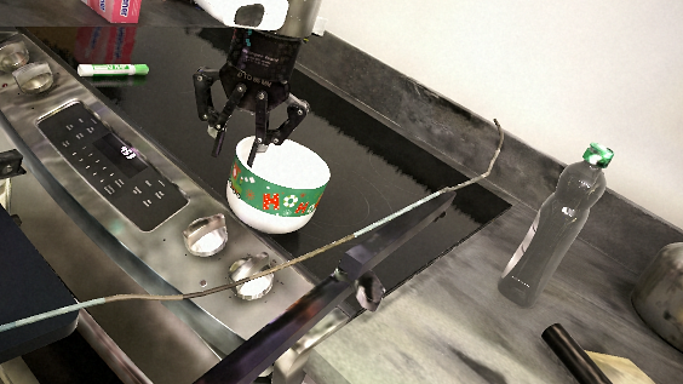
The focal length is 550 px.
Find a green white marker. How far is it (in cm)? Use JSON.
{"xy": [89, 72], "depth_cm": 89.4}
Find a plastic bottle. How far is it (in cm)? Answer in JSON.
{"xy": [523, 276], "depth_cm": 72.2}
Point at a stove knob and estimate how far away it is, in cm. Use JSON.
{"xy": [10, 52], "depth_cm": 88.2}
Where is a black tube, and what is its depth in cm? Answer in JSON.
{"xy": [554, 333], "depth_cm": 68.4}
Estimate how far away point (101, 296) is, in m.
0.797
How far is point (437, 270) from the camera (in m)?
0.763
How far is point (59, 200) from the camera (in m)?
0.759
